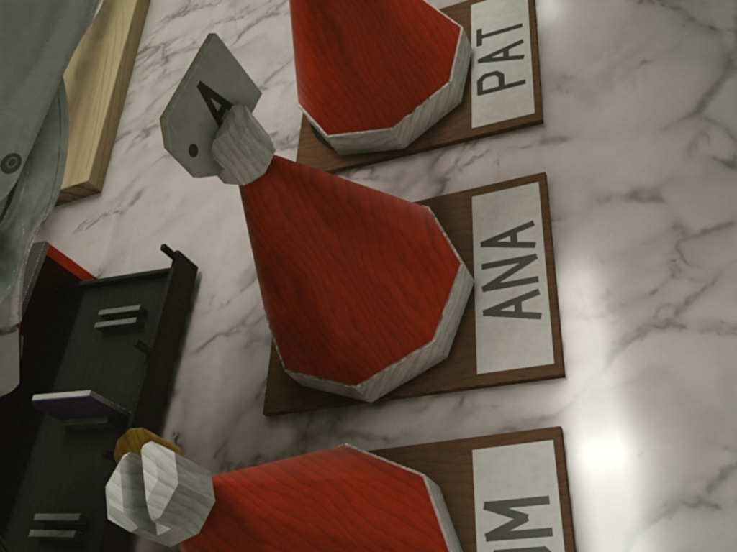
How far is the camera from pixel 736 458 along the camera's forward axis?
0.31m

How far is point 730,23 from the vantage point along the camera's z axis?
41.3cm

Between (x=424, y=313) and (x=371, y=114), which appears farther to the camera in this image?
(x=371, y=114)

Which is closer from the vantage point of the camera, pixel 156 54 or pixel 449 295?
pixel 449 295

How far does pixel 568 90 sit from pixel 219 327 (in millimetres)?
240

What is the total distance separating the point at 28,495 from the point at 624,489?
1.057 ft

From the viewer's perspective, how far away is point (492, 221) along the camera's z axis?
0.41 meters

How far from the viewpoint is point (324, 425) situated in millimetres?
393

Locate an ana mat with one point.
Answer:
(509, 248)

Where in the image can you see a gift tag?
(57, 403)

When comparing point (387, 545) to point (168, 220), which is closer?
point (387, 545)

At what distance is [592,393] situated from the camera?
13.53 inches

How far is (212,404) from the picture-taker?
429mm

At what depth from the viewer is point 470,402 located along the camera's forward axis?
36.6 cm

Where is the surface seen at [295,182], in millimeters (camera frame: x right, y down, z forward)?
(-30, -39, 324)

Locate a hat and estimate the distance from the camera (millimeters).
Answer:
(344, 310), 350 millimeters

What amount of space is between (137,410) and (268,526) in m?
0.18

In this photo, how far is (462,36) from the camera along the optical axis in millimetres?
464

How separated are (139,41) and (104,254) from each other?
0.717 ft

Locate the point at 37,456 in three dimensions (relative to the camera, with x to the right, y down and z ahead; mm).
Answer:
(-192, 104, 454)
